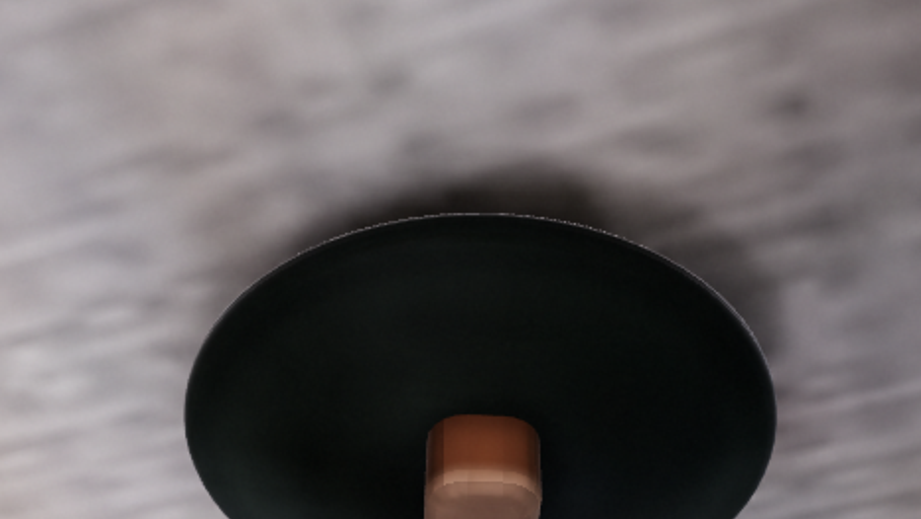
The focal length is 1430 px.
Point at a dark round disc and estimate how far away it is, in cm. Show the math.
Position in the image: (494, 448)
Endpoints: (183, 415), (777, 415)
Apparent size = 777 - 183 = 594 px
True size ≈ 6.0 cm
Distance from the camera = focal length * true size / apparent size = 1430 * 6.0 / 594 = 14.4 cm
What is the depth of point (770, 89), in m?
0.134
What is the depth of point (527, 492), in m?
0.132
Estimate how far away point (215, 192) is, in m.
0.143
